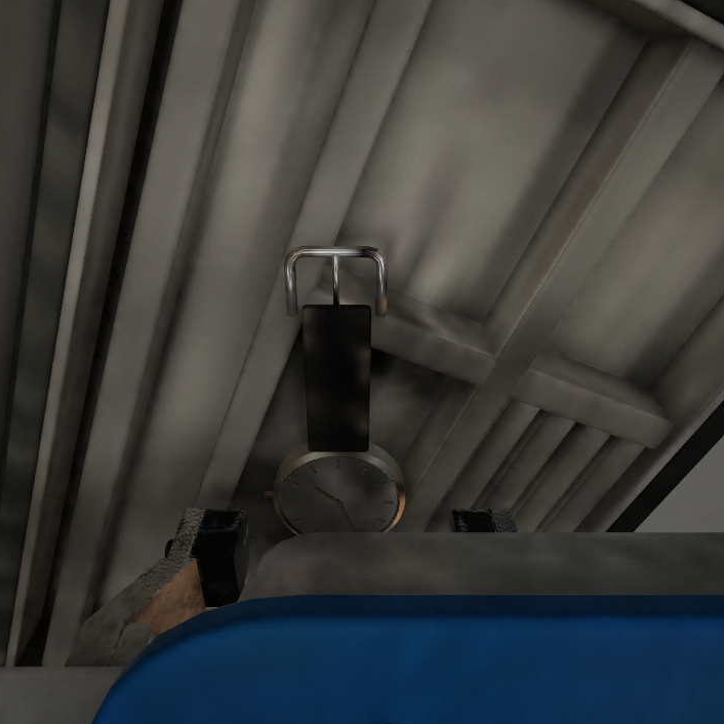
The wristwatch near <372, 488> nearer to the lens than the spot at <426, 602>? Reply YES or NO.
NO.
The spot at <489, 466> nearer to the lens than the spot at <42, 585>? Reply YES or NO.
YES.
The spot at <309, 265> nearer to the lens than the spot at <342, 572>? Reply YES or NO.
NO.
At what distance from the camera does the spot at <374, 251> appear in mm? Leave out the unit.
114
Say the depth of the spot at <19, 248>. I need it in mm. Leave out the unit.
120
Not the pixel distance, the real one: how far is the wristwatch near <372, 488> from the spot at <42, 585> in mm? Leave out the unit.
121
